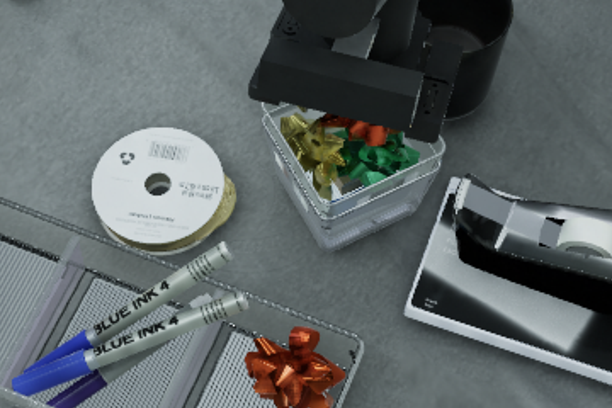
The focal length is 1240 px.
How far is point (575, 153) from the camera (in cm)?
97.5
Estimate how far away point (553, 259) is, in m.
0.861
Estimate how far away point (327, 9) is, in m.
0.665
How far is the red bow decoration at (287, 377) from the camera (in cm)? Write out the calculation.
Actual size ≈ 6.0 cm
Endpoints: (253, 388), (335, 363)
Size in the image = √((335 − 253)² + (388 − 363)²) = 86 px
Distance = focal length × actual size ÷ size in the image = 1240 × 6.0 ÷ 86 = 86.5 cm
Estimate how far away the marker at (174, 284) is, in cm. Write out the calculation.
Actual size ≈ 12.0 cm
Endpoints: (88, 341), (230, 248)
Size in the image = √((230 − 88)² + (341 − 248)²) = 170 px
Distance = focal length × actual size ÷ size in the image = 1240 × 12.0 ÷ 170 = 87.5 cm
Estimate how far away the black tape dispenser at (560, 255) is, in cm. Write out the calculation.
Actual size ≈ 6.7 cm
Endpoints: (552, 295), (572, 205)
Size in the image = √((572 − 552)² + (295 − 205)²) = 92 px
Distance = focal length × actual size ÷ size in the image = 1240 × 6.7 ÷ 92 = 90.3 cm
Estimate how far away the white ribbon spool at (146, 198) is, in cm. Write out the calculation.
Actual size ≈ 10.1 cm
Endpoints: (103, 225), (216, 156)
Size in the image = √((216 − 103)² + (225 − 156)²) = 132 px
Distance = focal length × actual size ÷ size in the image = 1240 × 10.1 ÷ 132 = 94.9 cm
